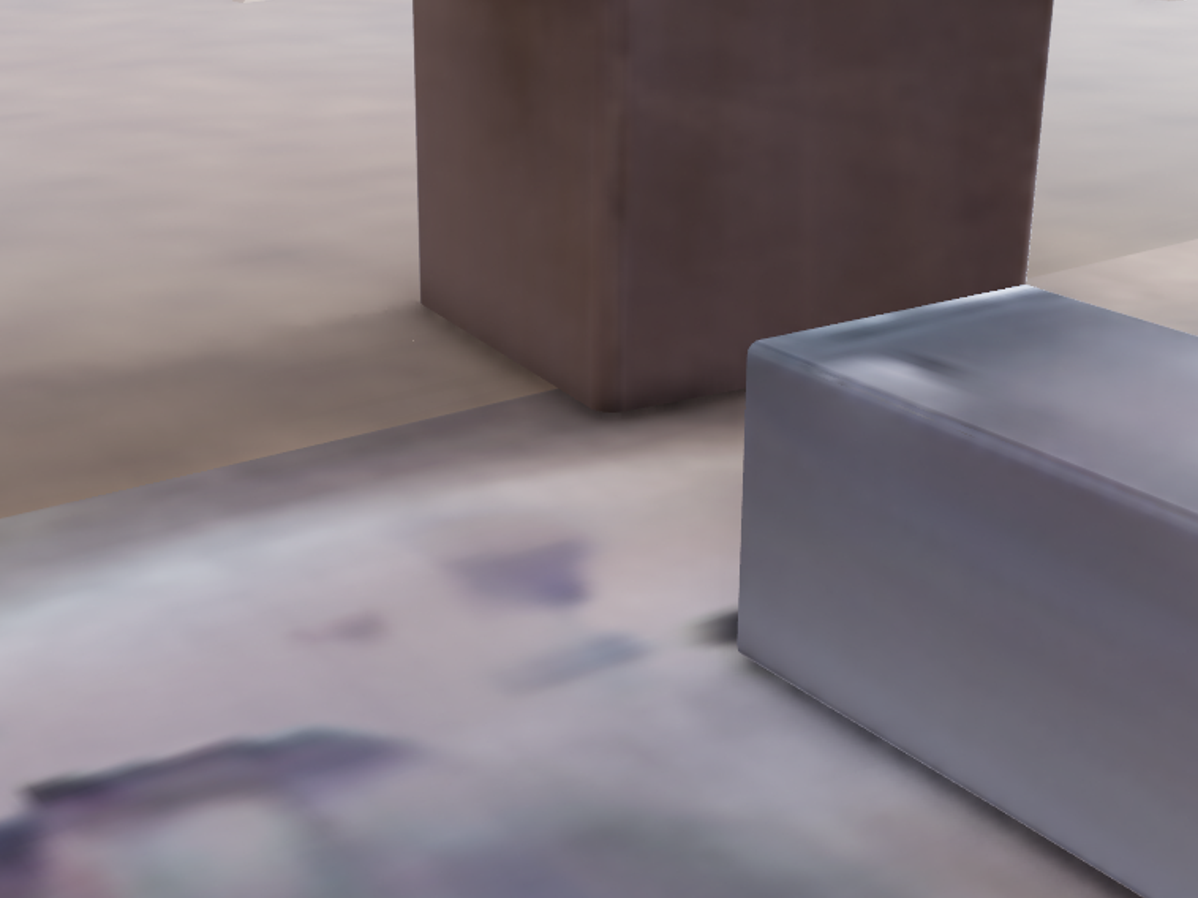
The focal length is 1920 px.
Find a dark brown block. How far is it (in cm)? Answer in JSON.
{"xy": [854, 46], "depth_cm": 30.8}
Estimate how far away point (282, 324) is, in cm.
35.2
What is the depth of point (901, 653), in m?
0.205
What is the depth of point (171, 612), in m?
0.243
